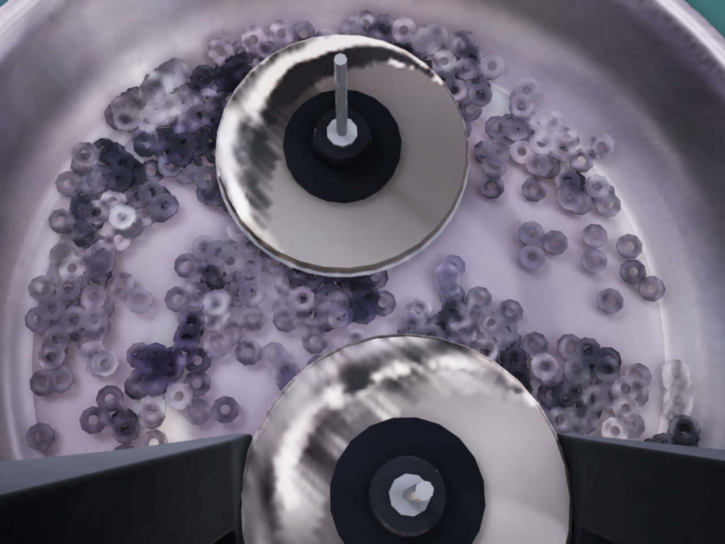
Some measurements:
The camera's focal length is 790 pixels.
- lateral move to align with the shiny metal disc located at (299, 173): Left 15 millimetres
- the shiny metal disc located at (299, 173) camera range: 118 millimetres
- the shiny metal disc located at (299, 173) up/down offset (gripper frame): Up 38 millimetres
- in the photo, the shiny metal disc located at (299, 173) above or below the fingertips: Above
